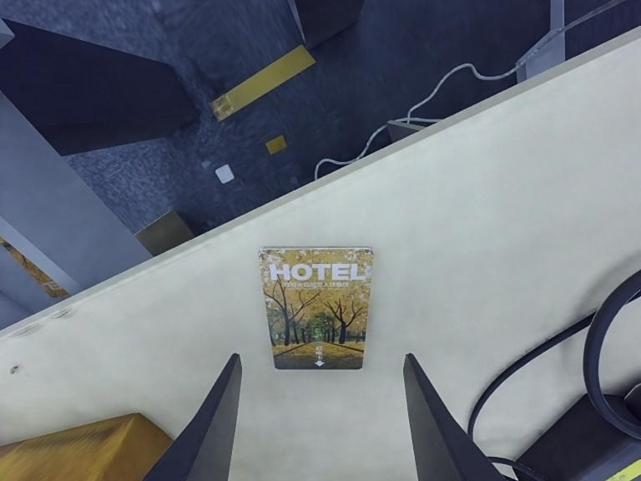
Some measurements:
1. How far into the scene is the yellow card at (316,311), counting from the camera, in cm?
13.2 cm
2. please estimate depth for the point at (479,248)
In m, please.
0.116 m
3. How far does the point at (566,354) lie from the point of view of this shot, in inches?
5.9 in
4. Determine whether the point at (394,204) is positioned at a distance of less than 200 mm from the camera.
yep
